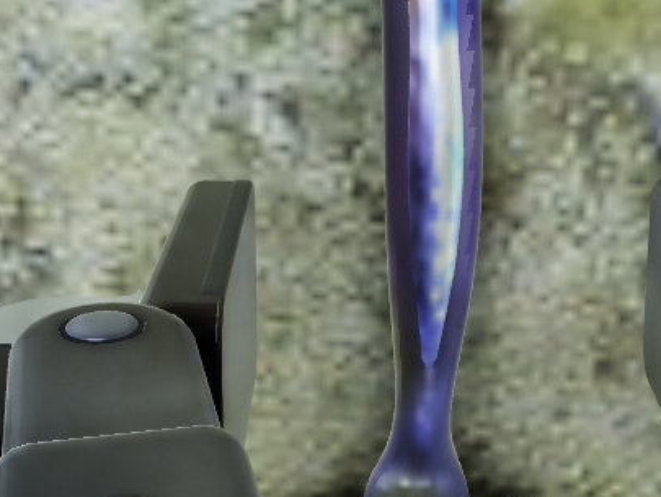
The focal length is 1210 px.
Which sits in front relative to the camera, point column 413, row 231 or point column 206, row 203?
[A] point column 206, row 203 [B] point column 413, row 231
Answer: [A] point column 206, row 203
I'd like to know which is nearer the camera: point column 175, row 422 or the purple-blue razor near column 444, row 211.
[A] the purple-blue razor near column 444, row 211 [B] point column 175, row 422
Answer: [B] point column 175, row 422
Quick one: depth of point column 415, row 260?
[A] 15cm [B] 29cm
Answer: [A] 15cm
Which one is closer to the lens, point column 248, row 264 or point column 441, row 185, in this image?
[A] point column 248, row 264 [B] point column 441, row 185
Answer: [A] point column 248, row 264
